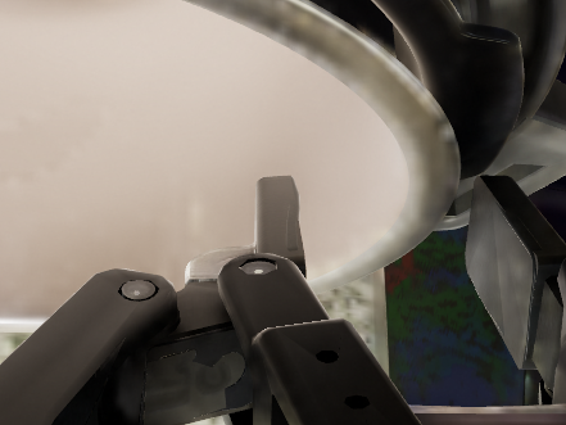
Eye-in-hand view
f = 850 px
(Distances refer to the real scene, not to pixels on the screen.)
Query: How much distance lies between the spot at 231,295 and the spot at 146,41, point to point?
Result: Around 17.7 centimeters
Query: How much distance lies between the spot at 8,416 and the spot at 488,398, point to point?
Result: Around 24.0 centimeters
Query: How much distance lies between the spot at 267,93 and the spot at 234,72, point to point?
Result: Around 1.8 centimeters
Query: How far into the scene is the spot at 234,72, counting from the camera?
Result: Around 25.7 centimeters
Query: At what distance from the camera does the spot at 267,93 appear?
Result: Around 24.5 centimeters
Query: Need depth of the spot at 146,41 from the camera.
Result: Around 27.8 centimeters
Query: What distance is the spot at 306,310 from the camera at?
Result: Around 11.5 centimeters
Query: Looking at this photo, what's the depth of the spot at 231,295?
Result: Around 11.9 centimeters
